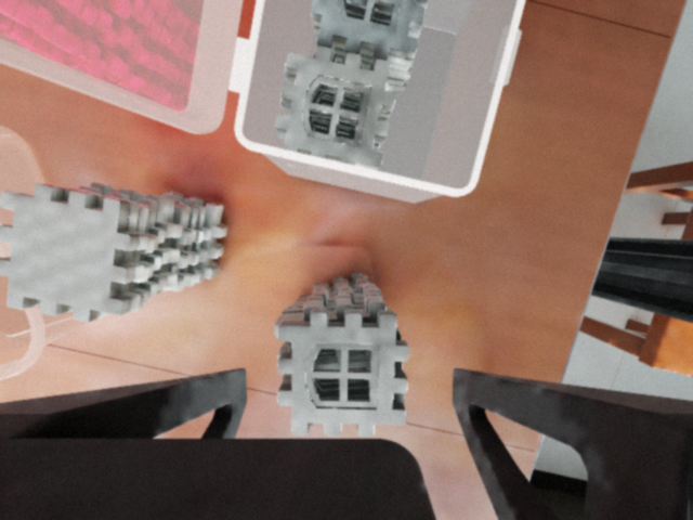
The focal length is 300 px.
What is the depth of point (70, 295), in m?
0.124
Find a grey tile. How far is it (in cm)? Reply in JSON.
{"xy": [161, 239], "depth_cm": 14.8}
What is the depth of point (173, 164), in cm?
20.3
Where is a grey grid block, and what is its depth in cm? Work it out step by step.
Pixel: (381, 392)
Endpoints: (279, 372), (404, 372)
Apparent size = 404 − 279 = 125 px
Real size ≈ 5.3 cm
Distance from the camera = focal length × real size ÷ apparent size = 300 × 5.3 ÷ 125 = 12.7 cm
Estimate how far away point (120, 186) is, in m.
0.204
